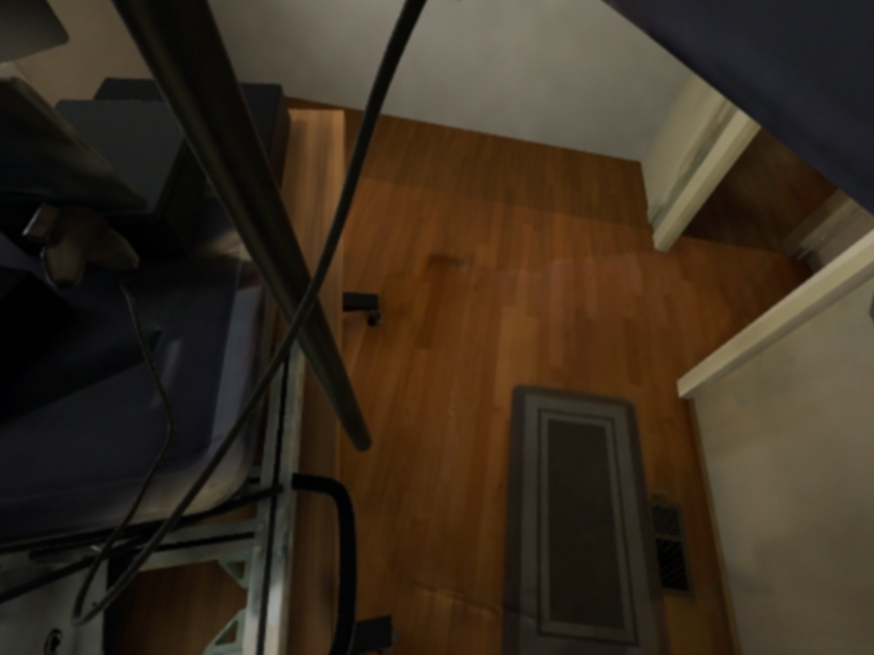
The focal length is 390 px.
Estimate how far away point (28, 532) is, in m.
0.33
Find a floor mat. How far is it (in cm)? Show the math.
Pixel: (589, 481)
Endpoints: (506, 519), (650, 519)
Size in the image = 650 - 506 = 144 px
Physical size ≈ 51.6 cm
Distance from the camera = focal length × physical size / size in the image = 390 × 51.6 / 144 = 139.8 cm
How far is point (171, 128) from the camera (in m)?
0.54
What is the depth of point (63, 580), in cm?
40.3
